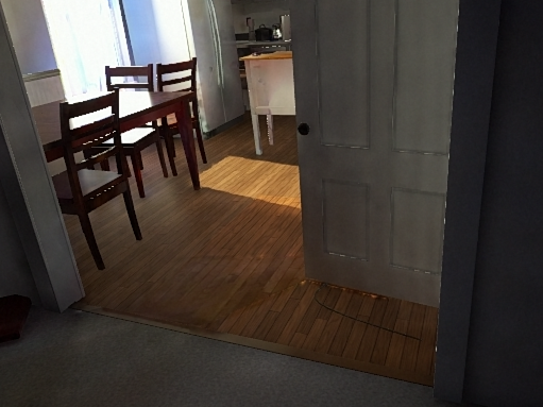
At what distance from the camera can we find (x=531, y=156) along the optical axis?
1175 mm

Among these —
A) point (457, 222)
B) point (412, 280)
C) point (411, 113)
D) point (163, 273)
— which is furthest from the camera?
point (163, 273)

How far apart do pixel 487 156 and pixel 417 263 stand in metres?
0.858

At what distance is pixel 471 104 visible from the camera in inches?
46.09

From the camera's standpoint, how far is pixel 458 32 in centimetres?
111.6

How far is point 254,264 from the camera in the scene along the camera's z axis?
2.551 meters

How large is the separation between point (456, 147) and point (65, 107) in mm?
1837

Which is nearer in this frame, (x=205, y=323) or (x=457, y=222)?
(x=457, y=222)

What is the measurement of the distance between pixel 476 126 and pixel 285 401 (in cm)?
113.5

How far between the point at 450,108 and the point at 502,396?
1.016 meters

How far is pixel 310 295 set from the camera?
2.229m

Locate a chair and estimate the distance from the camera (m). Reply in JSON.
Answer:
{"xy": [74, 193], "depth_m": 2.454}

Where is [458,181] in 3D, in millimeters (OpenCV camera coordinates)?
(526, -63, 1263)

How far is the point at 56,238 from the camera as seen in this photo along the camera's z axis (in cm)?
222.1

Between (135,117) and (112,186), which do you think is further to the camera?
(135,117)

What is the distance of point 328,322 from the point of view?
2.034 meters

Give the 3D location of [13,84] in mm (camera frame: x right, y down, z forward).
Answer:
(-1073, -496, 1944)

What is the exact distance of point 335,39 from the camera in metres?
1.796
